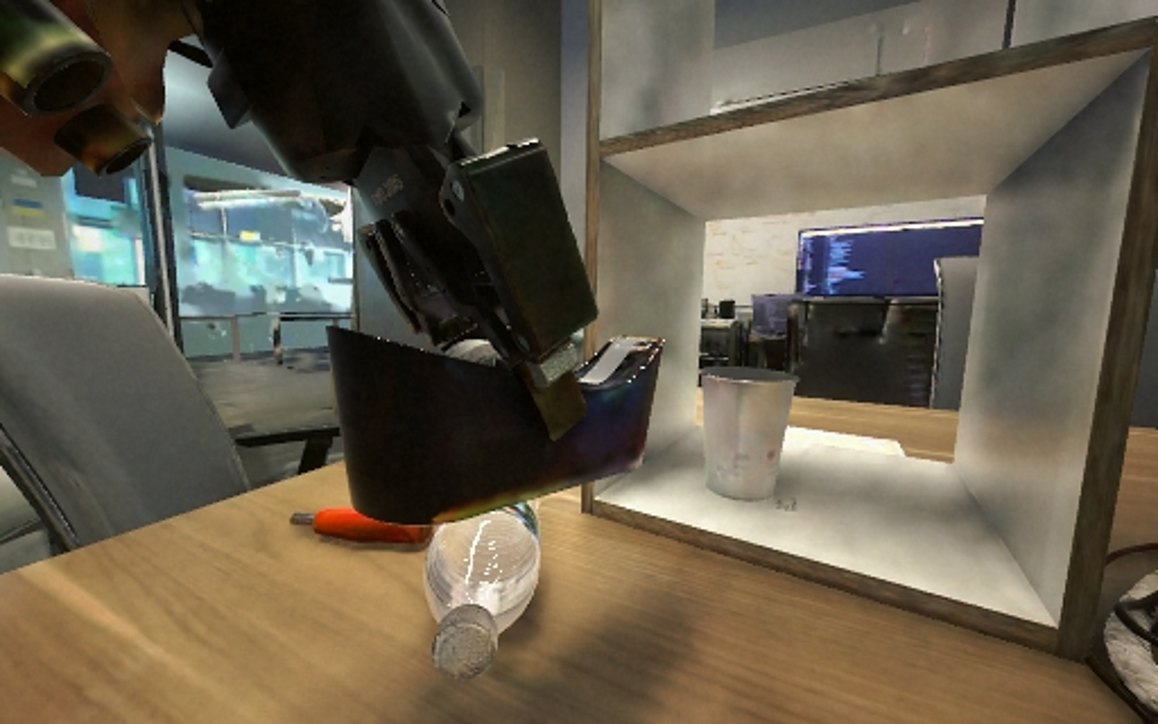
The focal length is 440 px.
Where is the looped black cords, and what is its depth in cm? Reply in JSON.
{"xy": [1120, 609], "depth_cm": 22.8}
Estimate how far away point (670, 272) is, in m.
0.50
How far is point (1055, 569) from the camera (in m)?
0.24
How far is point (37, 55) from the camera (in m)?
0.08
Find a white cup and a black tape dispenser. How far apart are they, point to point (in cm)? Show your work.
White cup: at (761, 399), depth ≈ 35.8 cm
Black tape dispenser: at (401, 458), depth ≈ 15.1 cm
Offset across the image ≈ 21.1 cm
Depth offset = 35.8 - 15.1 = 20.7 cm
Distance = √(offset across the image² + depth offset²) = √(21.1² + 20.7²) = 29.6 cm
